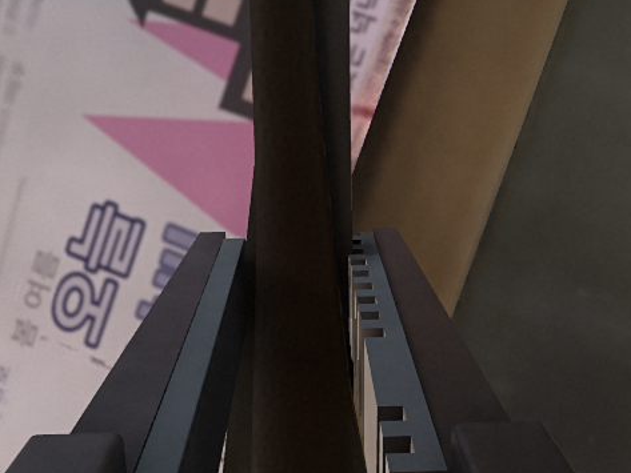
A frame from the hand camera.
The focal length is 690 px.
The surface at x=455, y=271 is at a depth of one hundred eighty millimetres.
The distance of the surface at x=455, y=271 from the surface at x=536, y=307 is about twenty-three millimetres.
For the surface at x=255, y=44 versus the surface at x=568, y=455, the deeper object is the surface at x=568, y=455.
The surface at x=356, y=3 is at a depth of one hundred sixty-seven millimetres.
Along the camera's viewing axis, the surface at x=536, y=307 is one hundred seventy-nine millimetres out.
